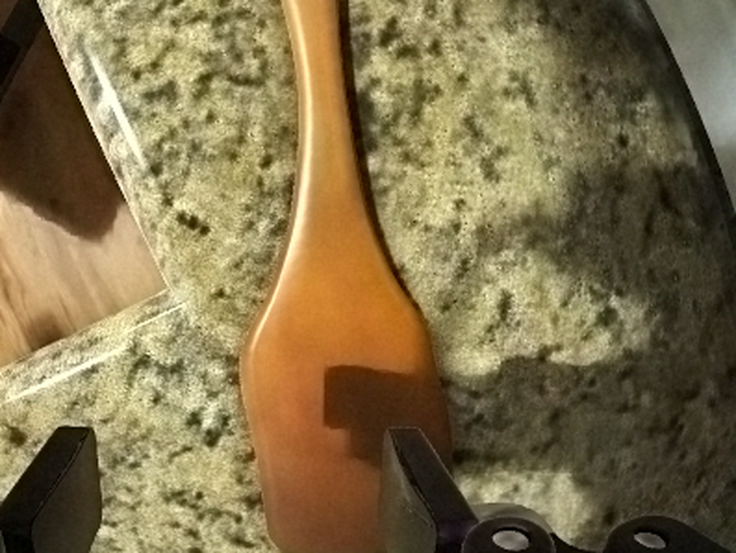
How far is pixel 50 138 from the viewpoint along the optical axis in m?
0.940

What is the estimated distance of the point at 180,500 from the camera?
196 millimetres

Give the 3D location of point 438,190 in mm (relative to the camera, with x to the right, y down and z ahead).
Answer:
(25, -30, 199)

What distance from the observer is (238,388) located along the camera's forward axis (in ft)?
0.640

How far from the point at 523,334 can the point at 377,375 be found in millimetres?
58

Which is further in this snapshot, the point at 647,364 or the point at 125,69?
the point at 647,364

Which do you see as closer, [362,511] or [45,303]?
[362,511]

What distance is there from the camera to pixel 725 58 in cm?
14.5

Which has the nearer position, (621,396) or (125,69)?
(125,69)

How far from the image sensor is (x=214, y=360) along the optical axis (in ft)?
0.632

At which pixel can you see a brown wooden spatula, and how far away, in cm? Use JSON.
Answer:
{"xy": [330, 362], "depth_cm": 19.3}

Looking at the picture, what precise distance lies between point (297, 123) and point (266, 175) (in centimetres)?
2.1

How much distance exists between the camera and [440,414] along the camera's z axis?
0.203 meters

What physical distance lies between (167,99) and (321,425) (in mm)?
124

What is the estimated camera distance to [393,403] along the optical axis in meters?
0.199

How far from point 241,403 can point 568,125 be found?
157 mm

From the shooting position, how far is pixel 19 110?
0.923 m

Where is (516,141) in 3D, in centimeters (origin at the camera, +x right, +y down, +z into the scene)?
(5.5, -4.8, 20.2)
